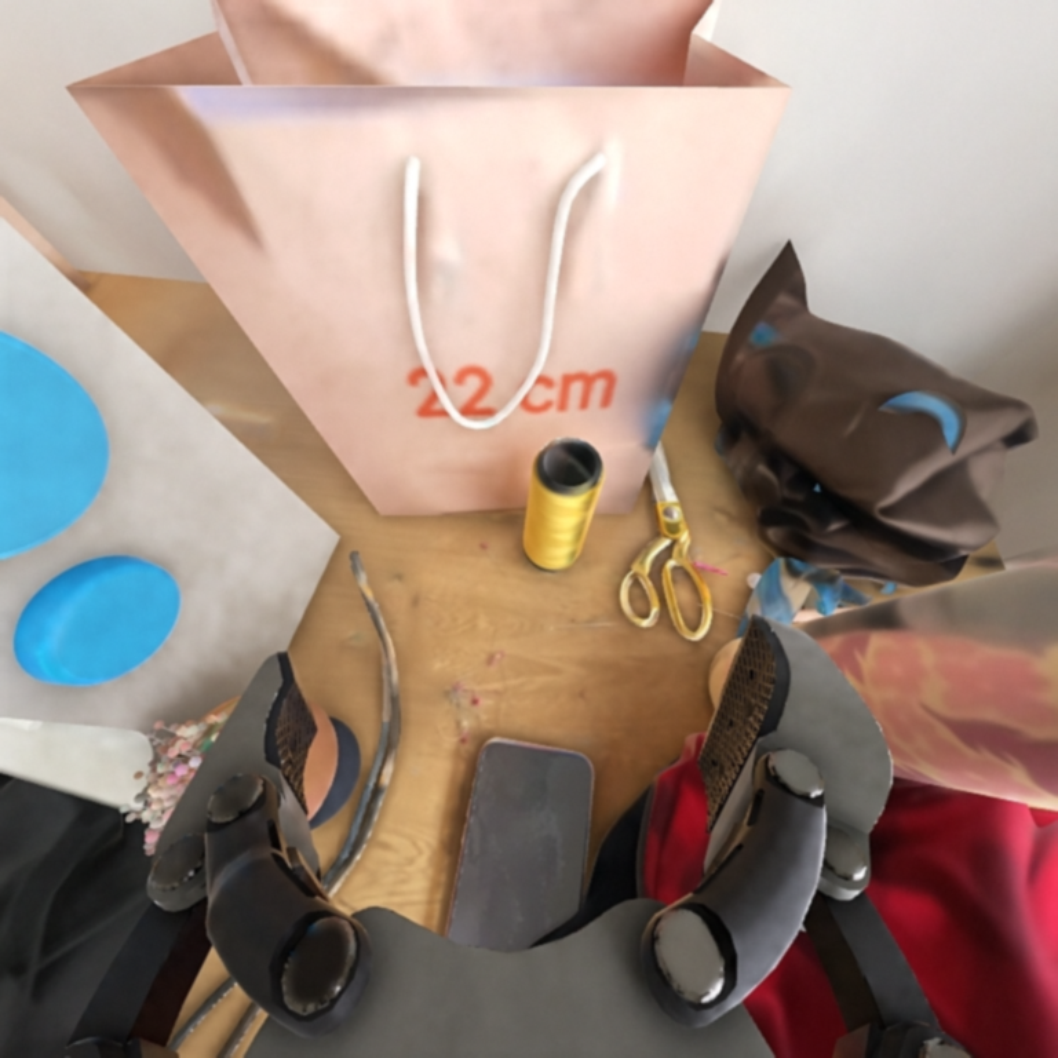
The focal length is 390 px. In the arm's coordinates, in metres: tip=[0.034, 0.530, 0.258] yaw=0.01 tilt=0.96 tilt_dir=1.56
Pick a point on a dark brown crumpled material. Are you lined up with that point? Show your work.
Dark brown crumpled material: at (814, 401)
Going straight down, the gripper lands at: (518, 668)
Gap right in the image ≈ 0.243 m
Gap up in the image ≈ 0.192 m
Image right, in the arm's axes = (cos(yaw), sin(yaw)) = (cos(0.01), sin(0.01)) = (1.000, 0.010)
Image up, in the arm's axes = (-sin(yaw), cos(yaw)) = (-0.010, 1.000)
Move = gap right × image right + gap up × image up = 0.243 × (1.000, 0.010) + 0.192 × (-0.010, 1.000) = (0.241, 0.194) m
Target = tip + move = (0.034, 0.530) + (0.241, 0.194) = (0.275, 0.724) m
Length of the move = √(0.241² + 0.194²) = 0.309 m
Lined up (within 0.02 m)? 0.309 ≥ 0.02, so no
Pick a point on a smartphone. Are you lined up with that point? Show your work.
Smartphone: at (520, 836)
Going straight down, the gripper lands at: (518, 668)
Gap right in the image ≈ 0.000 m
Gap up in the image ≈ -0.102 m
Image right, in the arm's axes = (cos(yaw), sin(yaw)) = (cos(0.01), sin(0.01)) = (1.000, 0.010)
Image up, in the arm's axes = (-sin(yaw), cos(yaw)) = (-0.010, 1.000)
Move = gap right × image right + gap up × image up = 0.000 × (1.000, 0.010) + (-0.102) × (-0.010, 1.000) = (0.001, -0.102) m
Target = tip + move = (0.034, 0.530) + (0.001, -0.102) = (0.035, 0.428) m
Length of the move = √(0.001² + (-0.102)²) = 0.102 m
Lined up (within 0.02 m)? 0.102 ≥ 0.02, so no
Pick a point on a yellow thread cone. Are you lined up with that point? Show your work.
Yellow thread cone: at (554, 509)
Going straight down, the gripper lands at: (518, 668)
Gap right in the image ≈ 0.023 m
Gap up in the image ≈ 0.080 m
Image right, in the arm's axes = (cos(yaw), sin(yaw)) = (cos(0.01), sin(0.01)) = (1.000, 0.010)
Image up, in the arm's axes = (-sin(yaw), cos(yaw)) = (-0.010, 1.000)
Move = gap right × image right + gap up × image up = 0.023 × (1.000, 0.010) + 0.080 × (-0.010, 1.000) = (0.022, 0.080) m
Target = tip + move = (0.034, 0.530) + (0.022, 0.080) = (0.056, 0.610) m
Length of the move = √(0.022² + 0.080²) = 0.083 m
Lined up (within 0.02 m)? 0.083 ≥ 0.02, so no
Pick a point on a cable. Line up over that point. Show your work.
Cable: at (386, 695)
Going straight down, the gripper lands at: (518, 668)
Gap right in the image ≈ -0.095 m
Gap up in the image ≈ -0.016 m
Image right, in the arm's axes = (cos(yaw), sin(yaw)) = (cos(0.01), sin(0.01)) = (1.000, 0.010)
Image up, in the arm's axes = (-sin(yaw), cos(yaw)) = (-0.010, 1.000)
Move = gap right × image right + gap up × image up = -0.095 × (1.000, 0.010) + (-0.016) × (-0.010, 1.000) = (-0.095, -0.017) m
Target = tip + move = (0.034, 0.530) + (-0.095, -0.017) = (-0.061, 0.513) m
Length of the move = √((-0.095)² + (-0.017)²) = 0.097 m
Lined up already (within 0.02 m)? 0.097 ≥ 0.02, so no
